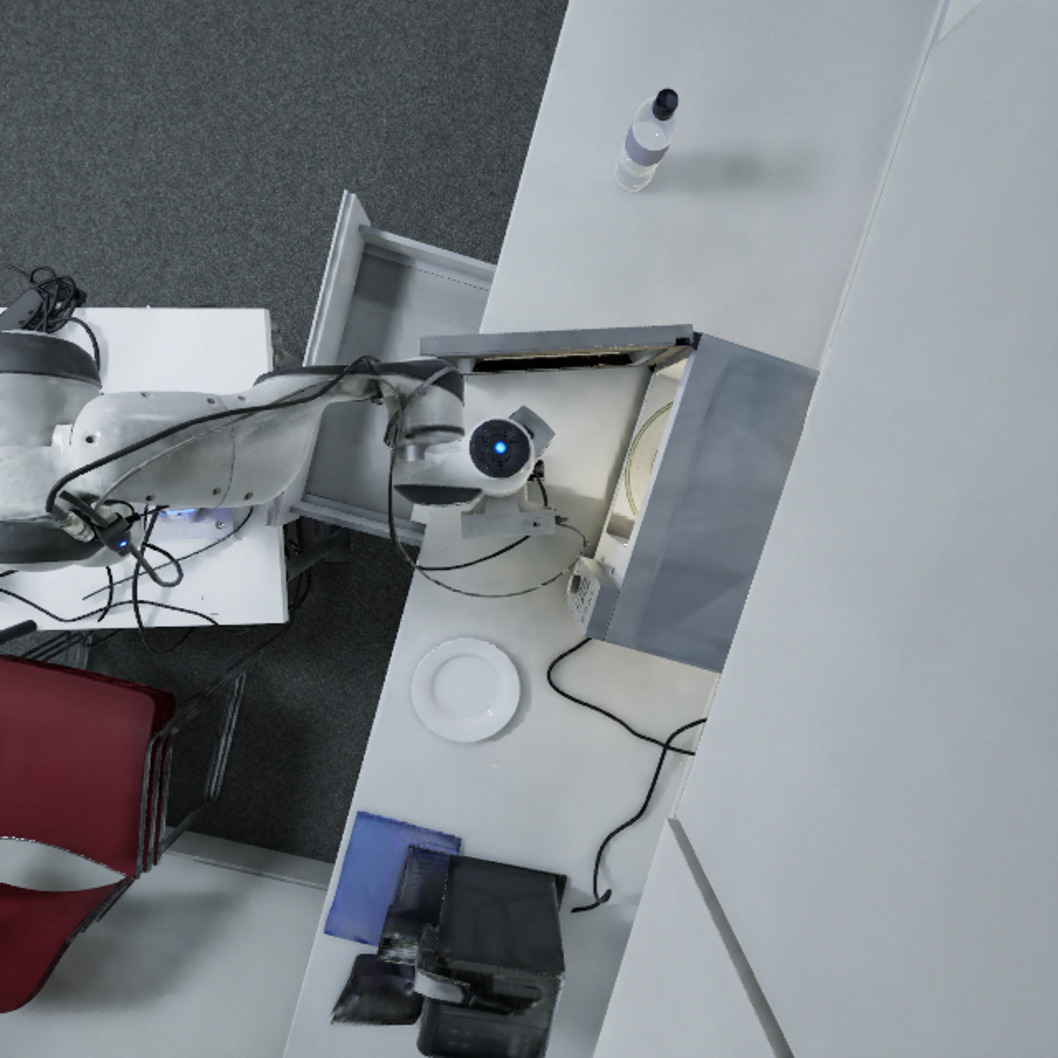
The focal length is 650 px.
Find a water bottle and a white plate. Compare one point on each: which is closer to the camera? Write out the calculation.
Water bottle: pixel (650, 144), depth ≈ 89.5 cm
White plate: pixel (473, 671), depth ≈ 114.6 cm
Compare the depths: 89.5 < 114.6
Closer to the camera: water bottle
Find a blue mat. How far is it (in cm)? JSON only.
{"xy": [382, 880], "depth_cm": 118.6}
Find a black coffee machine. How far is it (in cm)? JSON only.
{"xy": [514, 959], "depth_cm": 97.8}
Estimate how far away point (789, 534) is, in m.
0.455
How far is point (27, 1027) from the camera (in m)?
1.400
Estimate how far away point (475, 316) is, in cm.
126.4
